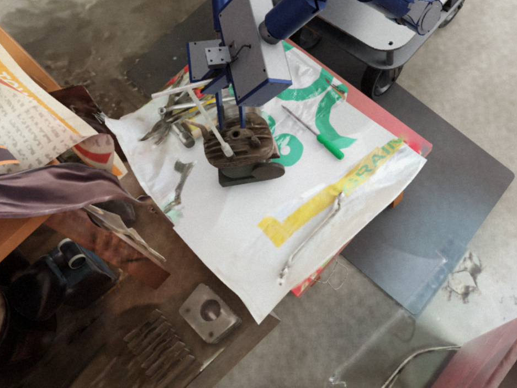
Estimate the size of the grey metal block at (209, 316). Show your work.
Real size ≈ 12.5 cm
Opposite edges: (189, 295), (226, 334)
Size in the image = √((226 - 189)² + (334 - 295)²) = 54 px
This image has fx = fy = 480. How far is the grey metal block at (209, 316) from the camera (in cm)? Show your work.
Depth = focal length × real size / size in the image = 480 × 12.5 / 54 = 111.1 cm
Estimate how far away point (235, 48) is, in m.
0.699
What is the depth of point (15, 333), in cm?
104.6
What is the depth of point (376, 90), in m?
1.537
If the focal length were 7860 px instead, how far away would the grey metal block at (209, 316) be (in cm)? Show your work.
Depth = focal length × real size / size in the image = 7860 × 12.5 / 54 = 1819.4 cm
